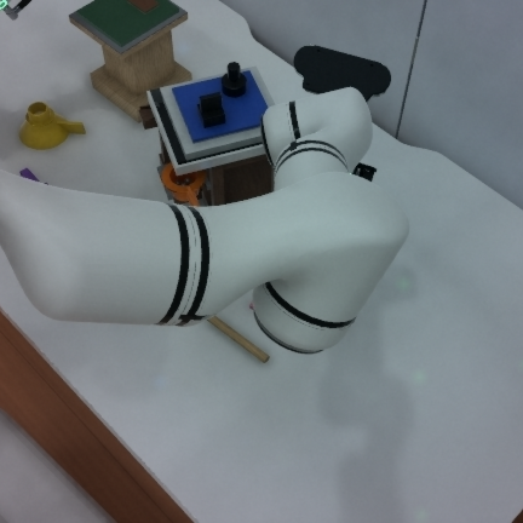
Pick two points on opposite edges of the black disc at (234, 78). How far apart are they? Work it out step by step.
Physical size ≈ 4.4 cm
Opposite edges: (234, 62), (234, 98)
Size in the image = 98 - 62 = 36 px
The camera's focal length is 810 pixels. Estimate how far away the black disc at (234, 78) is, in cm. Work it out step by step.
Distance = focal length * physical size / size in the image = 810 * 4.4 / 36 = 99.0 cm
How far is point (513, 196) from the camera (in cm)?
110.4
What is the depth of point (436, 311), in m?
1.009
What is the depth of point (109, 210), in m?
0.417
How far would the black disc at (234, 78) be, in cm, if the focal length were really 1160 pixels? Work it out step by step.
Distance = focal length * physical size / size in the image = 1160 * 4.4 / 36 = 141.8 cm
